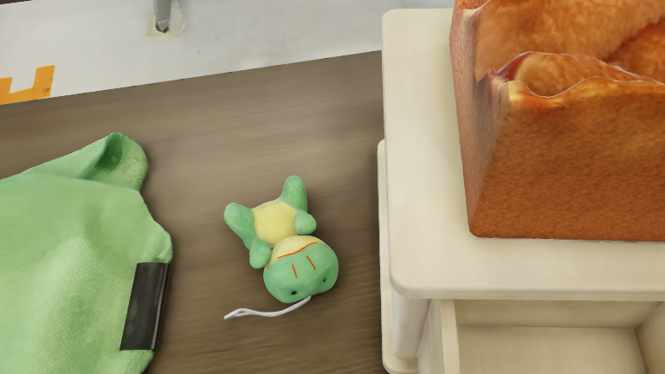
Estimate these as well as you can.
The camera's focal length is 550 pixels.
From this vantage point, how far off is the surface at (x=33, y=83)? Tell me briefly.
Looks like 142.9 cm.
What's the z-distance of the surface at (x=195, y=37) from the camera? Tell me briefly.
Roughly 151.3 cm.
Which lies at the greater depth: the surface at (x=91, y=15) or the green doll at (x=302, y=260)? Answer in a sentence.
The surface at (x=91, y=15) is further away.
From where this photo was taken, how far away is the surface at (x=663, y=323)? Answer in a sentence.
The camera is 24.7 cm from the surface at (x=663, y=323).
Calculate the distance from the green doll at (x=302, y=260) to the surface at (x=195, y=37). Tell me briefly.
About 135.6 cm, straight-line.
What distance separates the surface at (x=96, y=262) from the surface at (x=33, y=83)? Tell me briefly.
Looks like 133.3 cm.
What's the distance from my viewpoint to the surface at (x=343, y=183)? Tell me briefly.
Depth: 35.0 cm.
